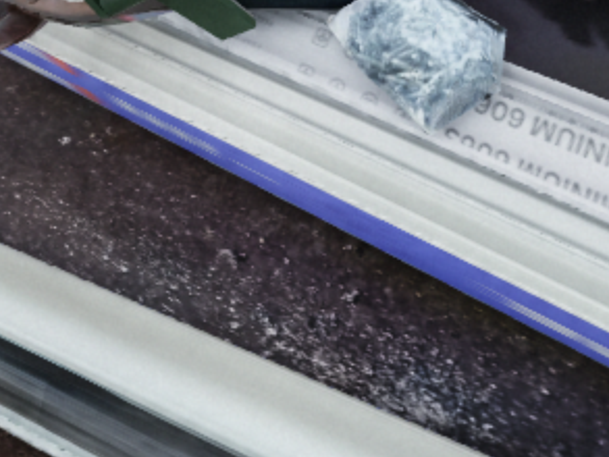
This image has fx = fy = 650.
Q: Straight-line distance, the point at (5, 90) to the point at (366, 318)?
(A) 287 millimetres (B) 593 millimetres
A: A
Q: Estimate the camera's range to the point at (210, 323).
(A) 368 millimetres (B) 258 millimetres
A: A
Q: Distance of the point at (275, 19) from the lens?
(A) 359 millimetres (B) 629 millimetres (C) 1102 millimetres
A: A
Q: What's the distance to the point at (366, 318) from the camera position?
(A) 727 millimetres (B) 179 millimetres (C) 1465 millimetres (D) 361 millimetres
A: D
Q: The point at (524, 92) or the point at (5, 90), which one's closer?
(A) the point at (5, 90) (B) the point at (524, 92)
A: B
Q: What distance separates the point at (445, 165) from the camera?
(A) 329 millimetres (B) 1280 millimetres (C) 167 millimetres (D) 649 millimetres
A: A
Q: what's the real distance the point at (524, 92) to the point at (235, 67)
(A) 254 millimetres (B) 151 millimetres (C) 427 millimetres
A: B
